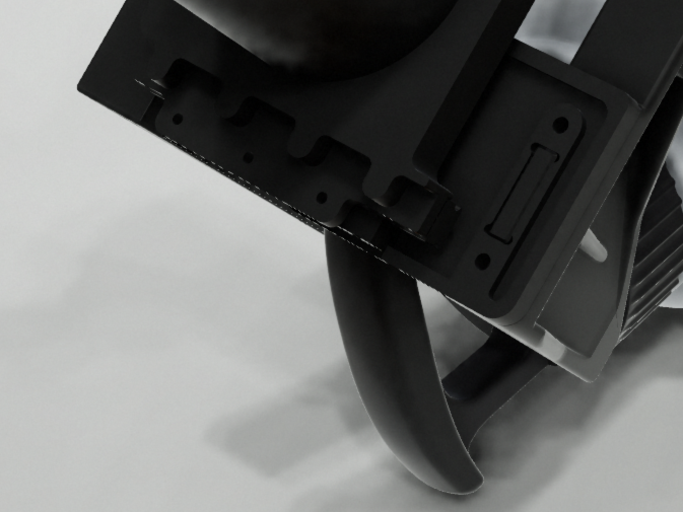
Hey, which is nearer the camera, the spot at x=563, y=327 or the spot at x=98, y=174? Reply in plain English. The spot at x=563, y=327 is closer.
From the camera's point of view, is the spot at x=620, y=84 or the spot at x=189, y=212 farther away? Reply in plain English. The spot at x=189, y=212.
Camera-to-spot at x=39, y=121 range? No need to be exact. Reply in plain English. About 78 centimeters.
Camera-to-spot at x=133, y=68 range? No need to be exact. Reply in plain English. Estimated at 61 centimeters.
